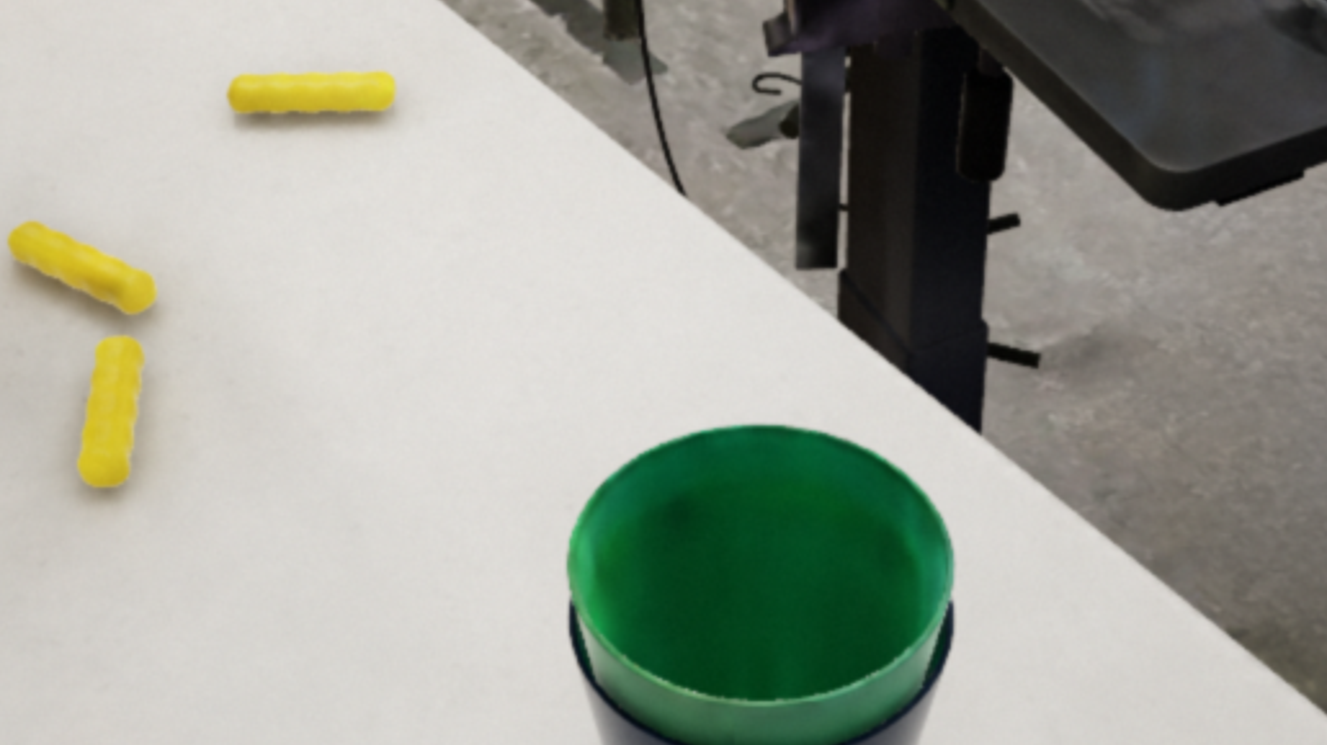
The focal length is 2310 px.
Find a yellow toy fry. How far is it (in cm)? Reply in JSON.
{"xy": [101, 449], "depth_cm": 61.8}
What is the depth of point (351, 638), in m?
0.582
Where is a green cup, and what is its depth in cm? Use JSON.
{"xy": [722, 591], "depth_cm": 52.0}
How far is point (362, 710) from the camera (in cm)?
56.5
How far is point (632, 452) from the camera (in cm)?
63.1
